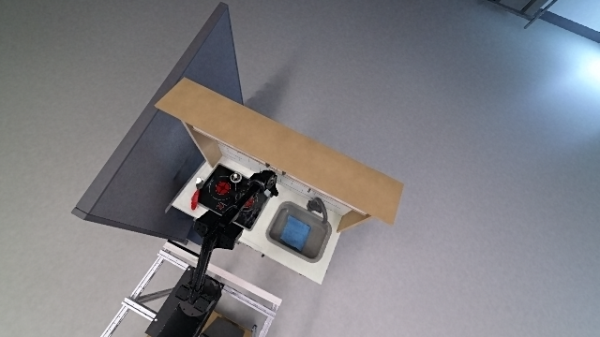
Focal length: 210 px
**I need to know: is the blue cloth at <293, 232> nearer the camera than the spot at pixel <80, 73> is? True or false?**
True

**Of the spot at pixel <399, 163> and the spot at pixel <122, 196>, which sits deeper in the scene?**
The spot at pixel <399, 163>

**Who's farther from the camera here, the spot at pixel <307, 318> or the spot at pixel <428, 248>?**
The spot at pixel <428, 248>

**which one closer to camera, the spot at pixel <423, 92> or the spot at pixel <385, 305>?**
The spot at pixel <385, 305>

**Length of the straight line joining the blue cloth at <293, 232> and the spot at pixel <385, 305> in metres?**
0.85 m

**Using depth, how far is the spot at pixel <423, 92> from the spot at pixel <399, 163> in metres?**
0.90 m

